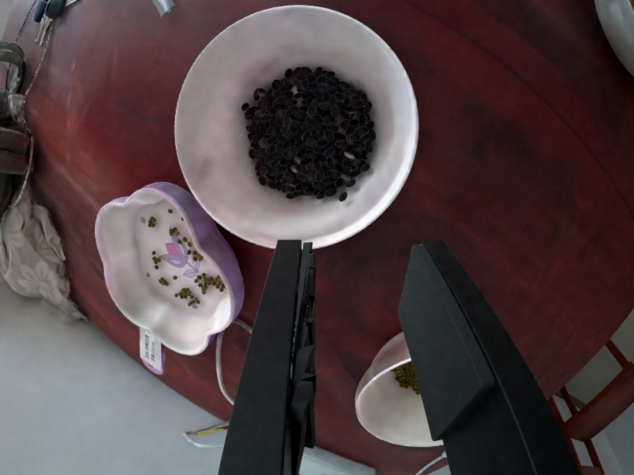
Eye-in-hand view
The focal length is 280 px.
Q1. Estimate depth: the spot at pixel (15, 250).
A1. Around 21.8 cm.

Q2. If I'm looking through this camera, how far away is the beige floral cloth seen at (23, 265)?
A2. Around 22.8 cm.

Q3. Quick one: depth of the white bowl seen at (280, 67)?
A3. Around 14.4 cm.

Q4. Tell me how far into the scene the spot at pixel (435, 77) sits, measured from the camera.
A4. Around 14.2 cm.

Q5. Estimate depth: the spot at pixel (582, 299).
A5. Around 16.4 cm.

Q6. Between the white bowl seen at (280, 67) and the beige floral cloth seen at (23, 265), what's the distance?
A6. Around 41.4 cm.

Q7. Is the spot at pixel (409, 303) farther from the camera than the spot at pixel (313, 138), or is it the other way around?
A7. The spot at pixel (313, 138).

